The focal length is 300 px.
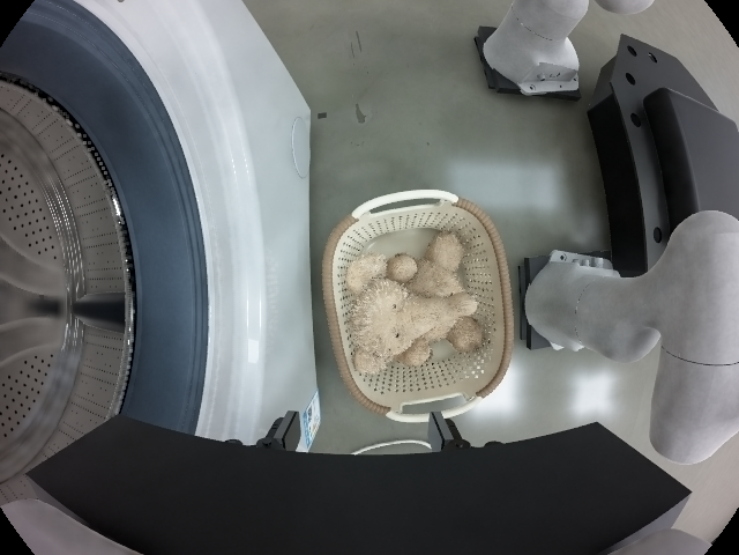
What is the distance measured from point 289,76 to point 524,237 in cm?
48.3

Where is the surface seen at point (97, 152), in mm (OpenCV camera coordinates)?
(-244, -112, 173)

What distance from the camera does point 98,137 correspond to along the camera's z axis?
5.94 inches

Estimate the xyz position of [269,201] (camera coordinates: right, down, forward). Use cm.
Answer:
(-11.4, -8.6, 32.2)

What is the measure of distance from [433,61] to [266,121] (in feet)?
1.347

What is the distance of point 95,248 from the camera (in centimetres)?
33.9

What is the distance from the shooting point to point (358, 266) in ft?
1.346

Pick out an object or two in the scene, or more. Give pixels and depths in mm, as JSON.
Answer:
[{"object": "plush toy", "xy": [410, 309], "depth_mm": 379}]

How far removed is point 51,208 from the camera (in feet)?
0.923

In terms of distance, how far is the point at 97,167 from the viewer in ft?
0.587

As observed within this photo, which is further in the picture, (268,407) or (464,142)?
(464,142)

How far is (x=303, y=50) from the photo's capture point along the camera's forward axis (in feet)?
1.663

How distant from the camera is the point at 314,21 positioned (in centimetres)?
50.0

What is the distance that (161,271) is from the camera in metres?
0.217

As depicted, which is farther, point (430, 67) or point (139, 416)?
point (430, 67)

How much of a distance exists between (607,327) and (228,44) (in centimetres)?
49.8

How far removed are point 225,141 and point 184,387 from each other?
22.5 centimetres

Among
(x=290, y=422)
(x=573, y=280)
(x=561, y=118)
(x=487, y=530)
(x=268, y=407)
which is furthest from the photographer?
(x=561, y=118)
